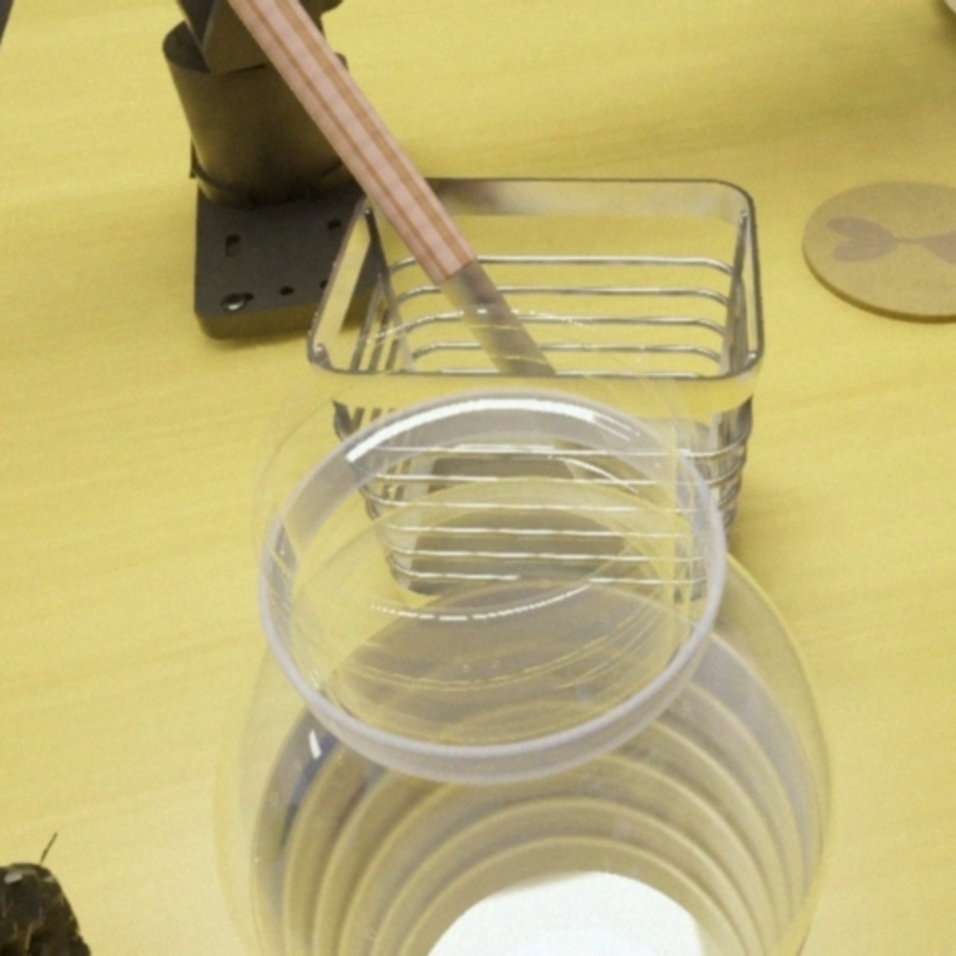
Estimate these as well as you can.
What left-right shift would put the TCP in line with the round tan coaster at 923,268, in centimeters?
12.9 cm right, roughly.
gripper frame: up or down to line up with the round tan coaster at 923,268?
It's down in the gripper's frame.
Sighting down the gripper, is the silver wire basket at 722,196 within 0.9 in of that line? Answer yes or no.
No
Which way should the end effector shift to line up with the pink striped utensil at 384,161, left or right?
Left, judging by the image.
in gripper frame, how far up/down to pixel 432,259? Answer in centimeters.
Go 1.3 cm up.
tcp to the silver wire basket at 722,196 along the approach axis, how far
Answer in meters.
It's 0.225 m.
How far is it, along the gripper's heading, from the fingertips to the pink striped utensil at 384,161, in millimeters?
Around 215 mm to go.
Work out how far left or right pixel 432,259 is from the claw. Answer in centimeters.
That's 4.1 cm left.
